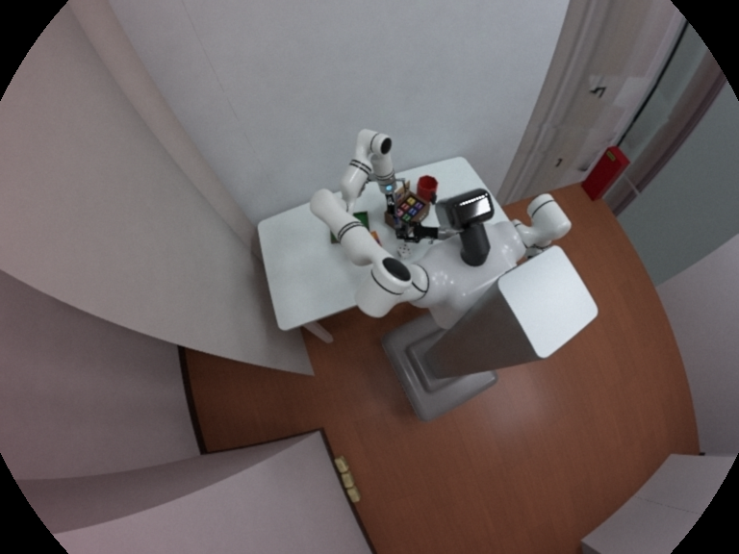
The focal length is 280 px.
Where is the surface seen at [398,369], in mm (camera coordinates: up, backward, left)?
(-489, -1426, -155)

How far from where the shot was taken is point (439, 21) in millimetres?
671

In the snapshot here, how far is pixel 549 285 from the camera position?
0.421 metres

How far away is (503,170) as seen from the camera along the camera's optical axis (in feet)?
5.431

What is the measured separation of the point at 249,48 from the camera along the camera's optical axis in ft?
1.942

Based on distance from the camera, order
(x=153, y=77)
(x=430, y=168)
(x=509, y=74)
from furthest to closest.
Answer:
(x=430, y=168) > (x=509, y=74) > (x=153, y=77)

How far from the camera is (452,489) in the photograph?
1.380 meters

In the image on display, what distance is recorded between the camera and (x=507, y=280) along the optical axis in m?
0.431

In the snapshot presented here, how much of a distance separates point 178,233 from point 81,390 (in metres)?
1.083

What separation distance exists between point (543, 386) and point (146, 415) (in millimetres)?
2552

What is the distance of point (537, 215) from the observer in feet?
1.995

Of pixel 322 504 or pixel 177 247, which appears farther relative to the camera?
pixel 322 504

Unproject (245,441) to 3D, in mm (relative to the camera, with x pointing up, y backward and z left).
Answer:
(-1133, -1577, 849)

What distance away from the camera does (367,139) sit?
2.164 ft

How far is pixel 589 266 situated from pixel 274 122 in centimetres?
243.9

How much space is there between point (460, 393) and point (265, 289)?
116.6cm

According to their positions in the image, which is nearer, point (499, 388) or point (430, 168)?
point (430, 168)
